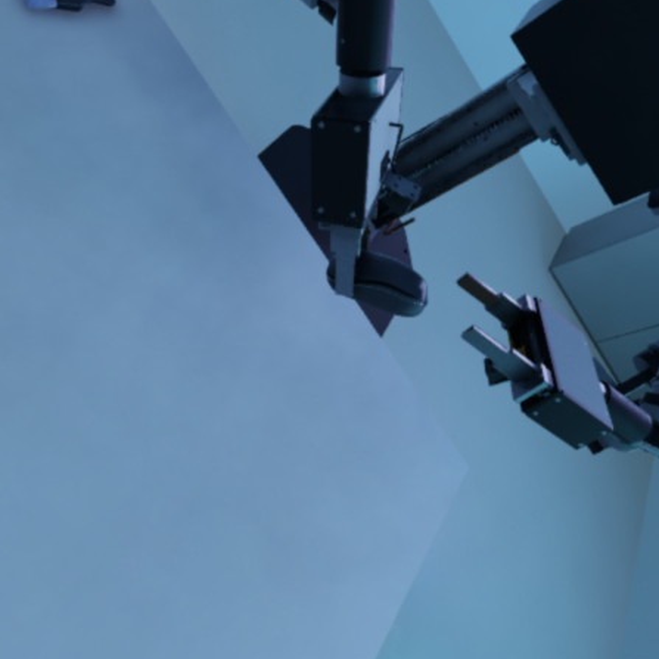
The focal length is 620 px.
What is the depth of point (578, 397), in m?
0.59
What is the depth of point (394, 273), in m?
0.58
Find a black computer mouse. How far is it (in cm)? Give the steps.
Location: (384, 273)
Edge pixels: (380, 309), (398, 261)
Apparent span = √((398 - 380)² + (309 - 261)²) = 51 px
True span ≈ 5.1 cm
Depth = focal length × true span / apparent span = 620 × 5.1 / 51 = 62.0 cm
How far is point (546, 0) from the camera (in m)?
0.97
